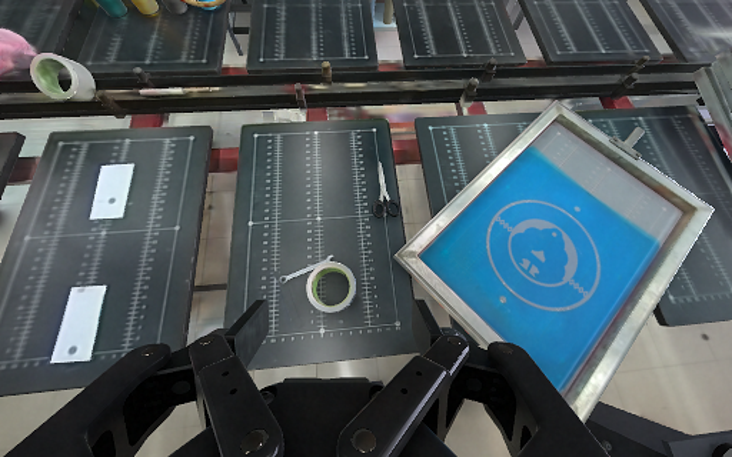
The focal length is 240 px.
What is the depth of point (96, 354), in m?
0.478
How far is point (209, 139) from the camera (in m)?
0.647
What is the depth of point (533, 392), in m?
0.075
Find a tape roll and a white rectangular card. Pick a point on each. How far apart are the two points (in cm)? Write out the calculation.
Tape roll: pixel (313, 300), depth ~ 48.0 cm
White rectangular card: pixel (82, 323), depth ~ 49.2 cm
Gap across the image ~ 47.3 cm
Depth gap = 49.2 - 48.0 = 1.2 cm
Distance = sqrt(gap across the image**2 + depth gap**2) = sqrt(47.3**2 + 1.2**2) = 47.3 cm
